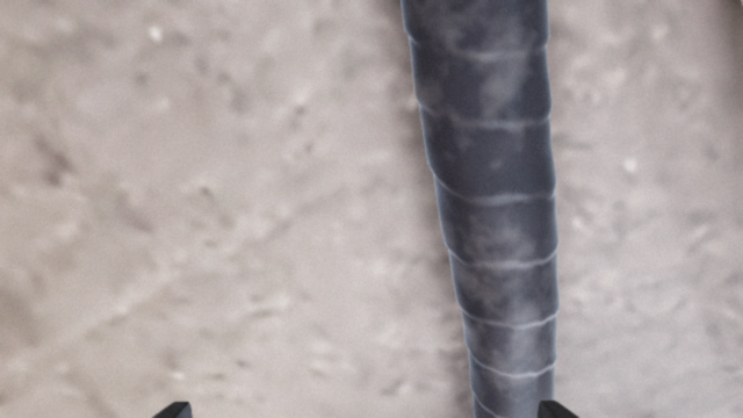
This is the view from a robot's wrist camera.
the point at (53, 23) left/right of gripper	left
left or right from the jaws to the point at (19, 403)	left
the point at (19, 77) target offset from the jaw tips	9 centimetres left, 5 centimetres up, 8 centimetres forward
the point at (19, 403) approach-axis distance ahead of gripper	9 centimetres
